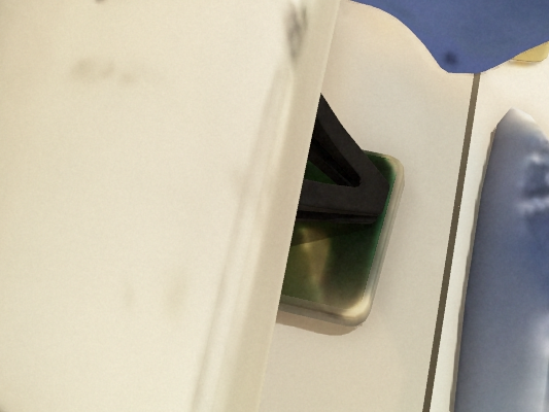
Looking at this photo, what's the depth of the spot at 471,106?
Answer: 55.4 centimeters.
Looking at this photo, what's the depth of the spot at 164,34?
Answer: 33.1 centimeters.
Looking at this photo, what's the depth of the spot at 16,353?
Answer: 29.5 centimeters.
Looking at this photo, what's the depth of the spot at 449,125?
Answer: 55.1 centimeters.
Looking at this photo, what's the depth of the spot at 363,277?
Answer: 51.0 centimeters.
